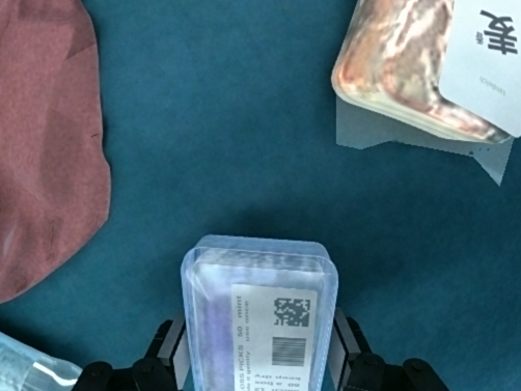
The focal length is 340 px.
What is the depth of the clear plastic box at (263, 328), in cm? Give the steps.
Actual size ~ 6.0 cm
Opposite edges: (185, 323), (330, 334)
Apparent size = sqrt((330 - 185)**2 + (334 - 323)**2) = 145 px
Depth = focal length * actual size / apparent size = 340 * 6.0 / 145 = 14.1 cm
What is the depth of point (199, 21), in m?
0.133
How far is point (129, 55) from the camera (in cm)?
13.8
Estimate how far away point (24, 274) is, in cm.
17.4
